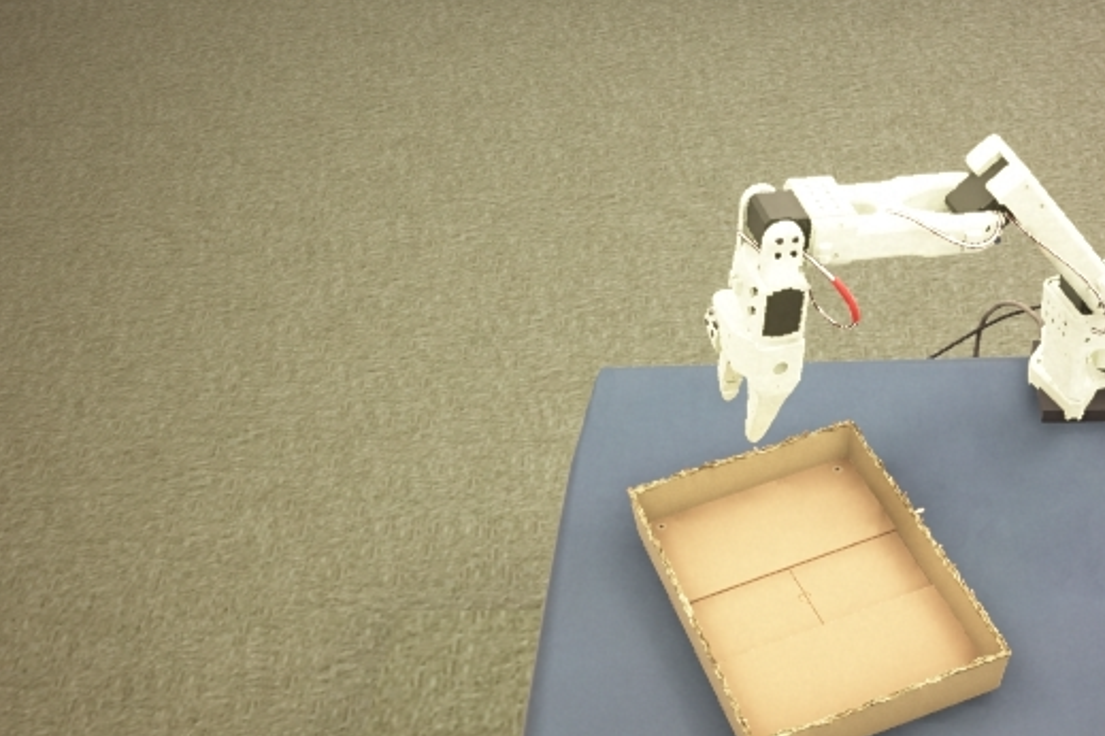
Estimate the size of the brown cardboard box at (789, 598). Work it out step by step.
Actual span: about 17.5 cm
Opposite edges: (692, 645), (930, 531)
Span in the image = sqrt((930 - 692)^2 + (645 - 531)^2) = 264 px
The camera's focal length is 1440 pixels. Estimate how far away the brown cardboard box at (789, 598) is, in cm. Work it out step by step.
Depth = focal length * actual span / span in the image = 1440 * 17.5 / 264 = 95.5 cm
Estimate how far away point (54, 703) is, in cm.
188.0
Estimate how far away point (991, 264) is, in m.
2.355
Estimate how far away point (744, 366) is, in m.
0.897
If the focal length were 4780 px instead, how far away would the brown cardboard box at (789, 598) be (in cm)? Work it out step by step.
Depth = focal length * actual span / span in the image = 4780 * 17.5 / 264 = 316.9 cm
